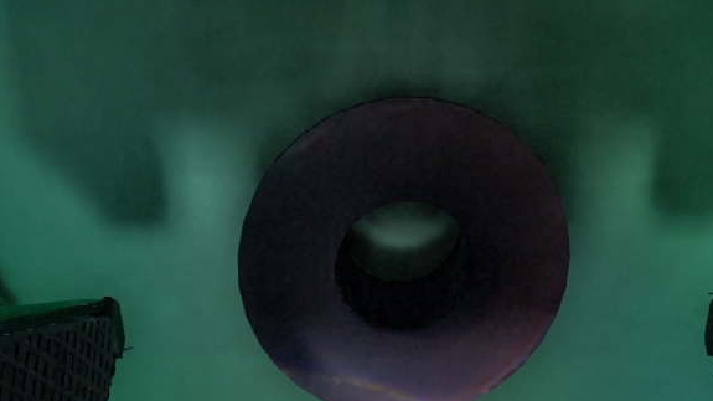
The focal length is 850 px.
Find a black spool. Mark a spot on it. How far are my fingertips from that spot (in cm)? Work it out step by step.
Where the fingertips would meet: pixel (397, 318), depth ~ 7.7 cm
Black spool: pixel (486, 328), depth ~ 8.7 cm
Ahead = object depth - fingertip depth = 8.7 - 7.7 = 1.0 cm
Right of the fingertips ~ 0.9 cm
Down from the fingertips ~ 0.1 cm
Distance = sqrt(ahead**2 + right**2 + down**2) = sqrt(1.0**2 + 0.9**2 + 0.1**2) = 1.3 cm
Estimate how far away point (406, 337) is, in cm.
8.7
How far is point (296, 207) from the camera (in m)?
0.08
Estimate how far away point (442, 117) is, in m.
0.08
